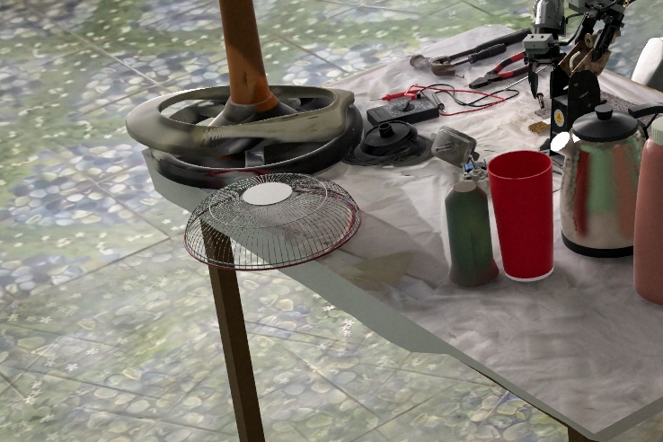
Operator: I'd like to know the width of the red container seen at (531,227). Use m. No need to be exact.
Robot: 0.1 m
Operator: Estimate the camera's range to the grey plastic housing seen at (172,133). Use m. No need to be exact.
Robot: 4.0 m
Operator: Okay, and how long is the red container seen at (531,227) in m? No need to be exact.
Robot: 0.2 m
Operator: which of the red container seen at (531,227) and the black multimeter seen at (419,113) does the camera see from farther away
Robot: the black multimeter
